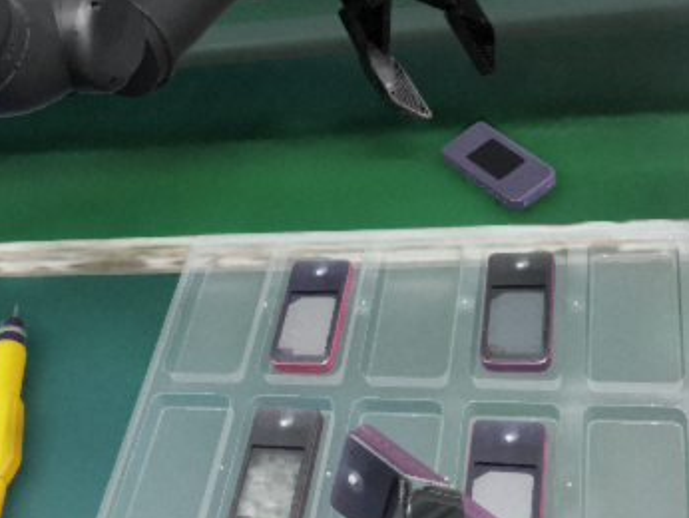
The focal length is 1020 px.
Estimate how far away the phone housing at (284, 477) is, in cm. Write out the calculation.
Real span ≈ 5.5 cm
Opposite edges: (240, 468), (310, 483)
Span in the image = √((310 − 240)² + (483 − 468)²) = 72 px
Depth = focal length × real span / span in the image = 1020 × 5.5 / 72 = 77.9 cm
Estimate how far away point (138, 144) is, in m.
1.141
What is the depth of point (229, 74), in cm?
118.5
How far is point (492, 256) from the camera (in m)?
0.851
